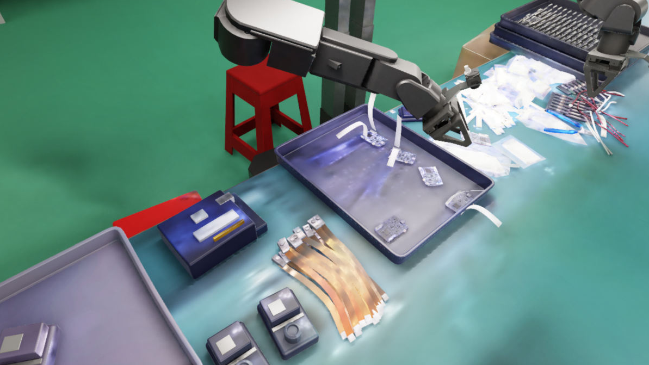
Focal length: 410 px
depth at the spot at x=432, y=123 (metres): 0.776
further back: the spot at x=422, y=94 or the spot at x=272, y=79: spot at x=272, y=79
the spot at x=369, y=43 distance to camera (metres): 0.756
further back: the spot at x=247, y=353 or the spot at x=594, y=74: spot at x=594, y=74
